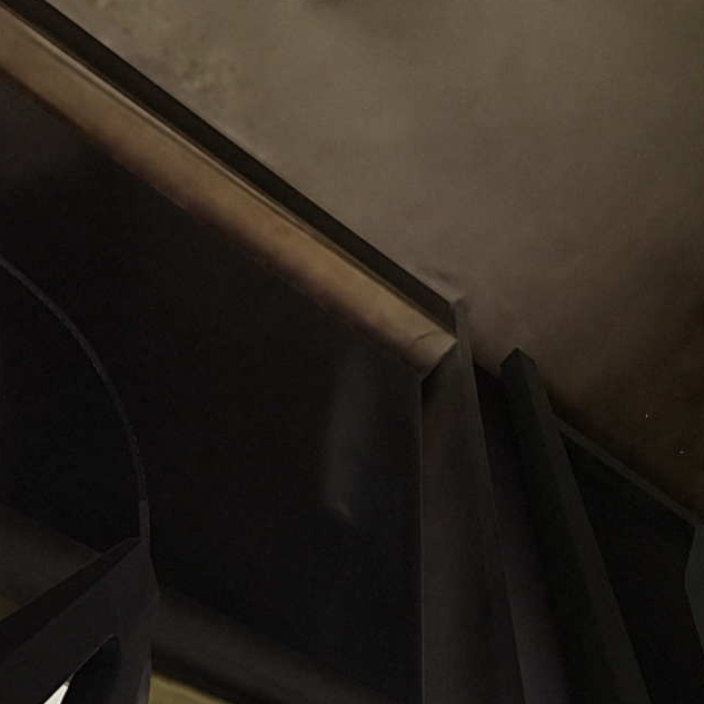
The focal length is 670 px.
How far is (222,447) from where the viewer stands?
19.94 inches

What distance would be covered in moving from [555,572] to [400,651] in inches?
8.54

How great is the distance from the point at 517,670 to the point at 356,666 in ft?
0.350

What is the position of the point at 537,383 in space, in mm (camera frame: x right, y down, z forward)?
(260, 45, 908)

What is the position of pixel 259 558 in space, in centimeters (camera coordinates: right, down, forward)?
(-5.9, 13.6, 44.6)

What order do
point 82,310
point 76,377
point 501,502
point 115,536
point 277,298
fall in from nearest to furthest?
point 115,536, point 76,377, point 82,310, point 501,502, point 277,298

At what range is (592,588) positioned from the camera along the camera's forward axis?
0.562 m

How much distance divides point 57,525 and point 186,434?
127 millimetres

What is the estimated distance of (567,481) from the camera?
0.710 metres

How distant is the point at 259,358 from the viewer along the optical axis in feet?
2.067

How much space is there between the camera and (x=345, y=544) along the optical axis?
507 mm

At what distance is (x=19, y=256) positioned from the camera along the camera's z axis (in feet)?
1.732

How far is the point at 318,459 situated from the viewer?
1.863 ft

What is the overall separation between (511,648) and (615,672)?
111 millimetres

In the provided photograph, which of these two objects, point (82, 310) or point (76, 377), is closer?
point (76, 377)

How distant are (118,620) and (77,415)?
369 mm

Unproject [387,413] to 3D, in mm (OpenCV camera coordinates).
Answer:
(39, 66, 705)

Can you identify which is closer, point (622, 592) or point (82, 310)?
point (82, 310)

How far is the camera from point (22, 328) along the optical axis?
1.553 feet

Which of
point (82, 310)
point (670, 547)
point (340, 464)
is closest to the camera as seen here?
point (82, 310)

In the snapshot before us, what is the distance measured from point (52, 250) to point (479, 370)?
588mm

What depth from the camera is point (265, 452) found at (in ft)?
1.747

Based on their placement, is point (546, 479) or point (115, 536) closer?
point (115, 536)
